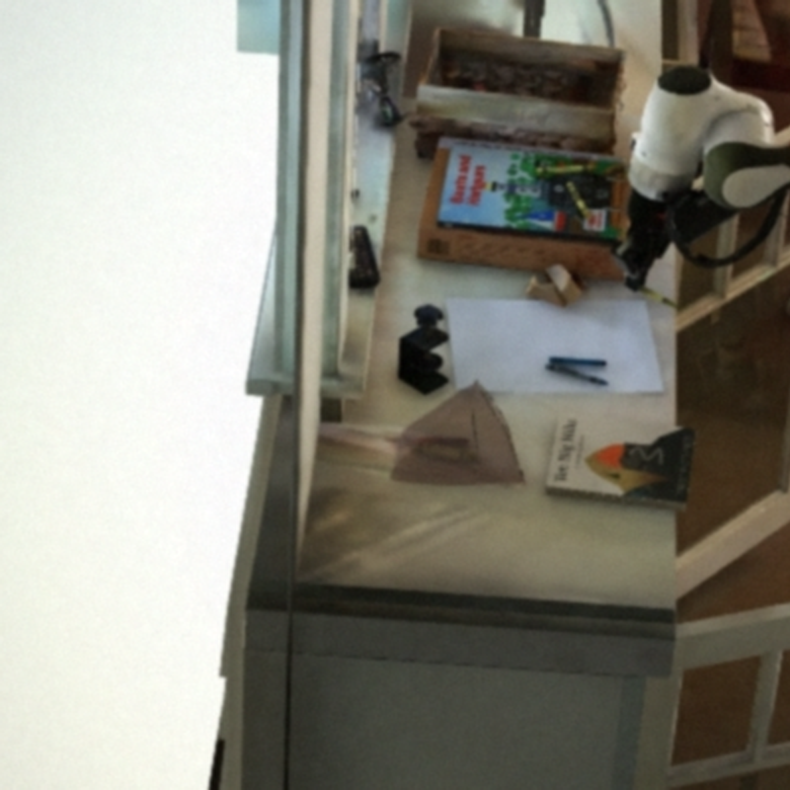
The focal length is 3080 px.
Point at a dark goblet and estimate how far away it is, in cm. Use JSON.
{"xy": [376, 85], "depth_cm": 445.4}
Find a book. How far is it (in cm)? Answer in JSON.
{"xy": [591, 463], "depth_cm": 398.0}
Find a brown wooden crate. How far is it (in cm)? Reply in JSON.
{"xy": [506, 111], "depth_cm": 449.8}
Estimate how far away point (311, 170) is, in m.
3.484
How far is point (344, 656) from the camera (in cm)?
375.8
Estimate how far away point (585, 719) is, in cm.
381.4
